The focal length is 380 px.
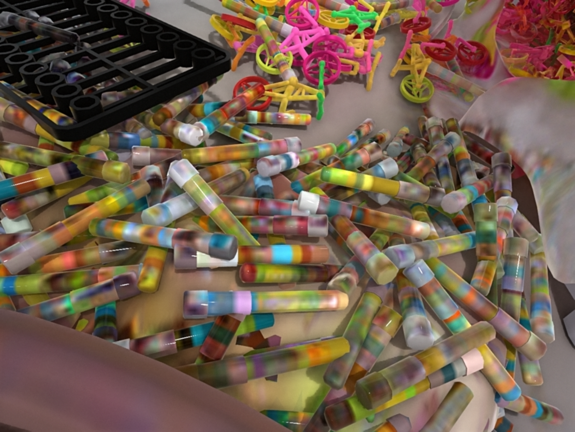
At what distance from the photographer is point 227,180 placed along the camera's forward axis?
0.176 m

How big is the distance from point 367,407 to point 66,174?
14.8 cm

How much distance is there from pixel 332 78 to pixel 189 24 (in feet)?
0.446

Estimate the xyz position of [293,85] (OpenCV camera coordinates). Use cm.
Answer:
(0.4, -9.2, 26.7)

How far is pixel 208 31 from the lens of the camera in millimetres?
314

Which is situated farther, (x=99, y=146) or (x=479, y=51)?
(x=479, y=51)

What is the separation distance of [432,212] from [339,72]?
131 mm

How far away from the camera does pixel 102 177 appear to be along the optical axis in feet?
0.536

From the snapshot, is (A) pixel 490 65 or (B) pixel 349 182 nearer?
(B) pixel 349 182

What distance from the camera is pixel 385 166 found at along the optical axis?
18.5 cm

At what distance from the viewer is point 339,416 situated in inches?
4.73

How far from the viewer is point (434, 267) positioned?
156mm

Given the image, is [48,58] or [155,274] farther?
[48,58]

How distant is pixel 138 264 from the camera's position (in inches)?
6.07

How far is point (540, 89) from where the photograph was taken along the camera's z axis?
0.224 meters

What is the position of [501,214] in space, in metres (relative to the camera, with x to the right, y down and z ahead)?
(0.102, -0.001, 0.180)

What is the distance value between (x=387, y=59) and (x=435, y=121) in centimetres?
14.9

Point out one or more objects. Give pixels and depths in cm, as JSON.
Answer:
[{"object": "candy stick", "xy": [384, 383], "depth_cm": 11.9}, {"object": "black grid tray", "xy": [45, 82], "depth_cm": 18.4}, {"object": "toy bicycle", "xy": [348, 40], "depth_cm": 31.3}]
